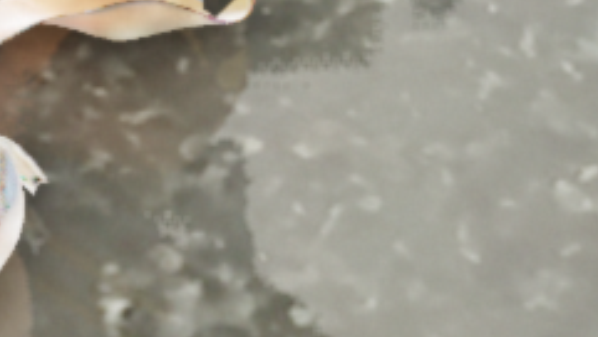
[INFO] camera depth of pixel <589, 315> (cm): 52.3
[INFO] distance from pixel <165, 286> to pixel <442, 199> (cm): 7.1
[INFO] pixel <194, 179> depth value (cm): 53.8
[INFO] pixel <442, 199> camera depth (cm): 53.9
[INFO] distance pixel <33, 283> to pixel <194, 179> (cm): 4.8
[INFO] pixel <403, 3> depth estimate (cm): 57.4
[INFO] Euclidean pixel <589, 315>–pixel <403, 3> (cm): 10.0
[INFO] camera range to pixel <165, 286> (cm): 52.0
